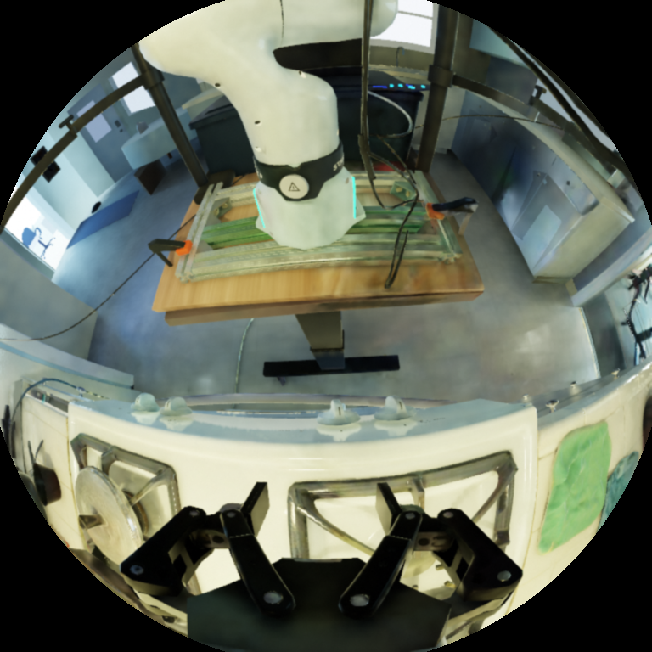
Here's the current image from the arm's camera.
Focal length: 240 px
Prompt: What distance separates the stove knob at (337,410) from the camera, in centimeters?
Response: 26.7 cm

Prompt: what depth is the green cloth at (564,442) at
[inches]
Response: 6.6 in

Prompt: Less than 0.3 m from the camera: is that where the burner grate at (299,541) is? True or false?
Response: True

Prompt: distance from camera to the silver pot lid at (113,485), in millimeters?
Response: 159 mm

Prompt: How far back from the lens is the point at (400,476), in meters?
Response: 0.195 m

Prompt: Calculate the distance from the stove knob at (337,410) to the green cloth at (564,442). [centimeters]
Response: 32.9 cm

